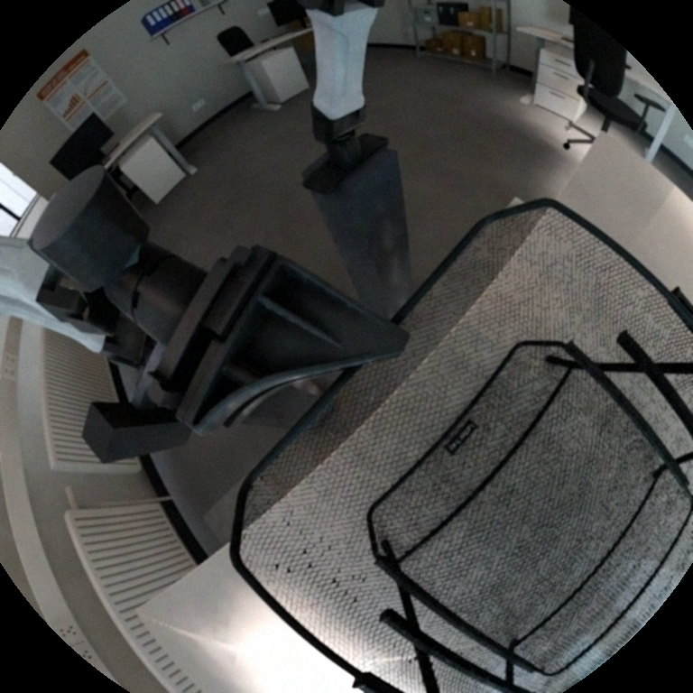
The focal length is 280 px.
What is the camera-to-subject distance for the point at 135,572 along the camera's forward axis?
22.66 inches

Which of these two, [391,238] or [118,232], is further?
[391,238]

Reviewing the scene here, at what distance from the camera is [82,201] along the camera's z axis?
0.257 ft

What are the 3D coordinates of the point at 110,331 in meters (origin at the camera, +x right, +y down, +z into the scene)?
(-0.187, -0.012, 0.168)

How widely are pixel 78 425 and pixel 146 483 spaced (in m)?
0.47

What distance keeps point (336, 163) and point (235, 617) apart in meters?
0.80

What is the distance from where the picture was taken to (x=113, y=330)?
0.17 meters

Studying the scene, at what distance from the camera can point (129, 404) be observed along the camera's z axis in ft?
0.46

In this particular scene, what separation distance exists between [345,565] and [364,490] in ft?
0.34

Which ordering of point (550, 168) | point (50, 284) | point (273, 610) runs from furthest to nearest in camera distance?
point (550, 168) > point (50, 284) > point (273, 610)

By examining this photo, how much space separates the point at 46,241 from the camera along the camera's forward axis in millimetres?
73

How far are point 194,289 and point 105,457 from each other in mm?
108

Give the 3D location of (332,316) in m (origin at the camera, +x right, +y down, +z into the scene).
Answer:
(-0.007, -0.016, 0.147)

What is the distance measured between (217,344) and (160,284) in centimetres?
5.8

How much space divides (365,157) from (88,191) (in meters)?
0.50

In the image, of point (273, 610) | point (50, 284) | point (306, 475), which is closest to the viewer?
point (273, 610)

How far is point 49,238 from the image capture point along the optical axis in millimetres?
73

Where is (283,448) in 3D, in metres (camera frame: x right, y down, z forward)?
(-0.035, 0.057, 0.149)

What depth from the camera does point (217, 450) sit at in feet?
3.80

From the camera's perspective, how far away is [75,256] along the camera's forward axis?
0.09m

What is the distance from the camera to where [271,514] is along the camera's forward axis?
1.017ft

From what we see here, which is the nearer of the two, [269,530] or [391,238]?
[269,530]

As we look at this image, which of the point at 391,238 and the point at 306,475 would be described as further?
the point at 306,475
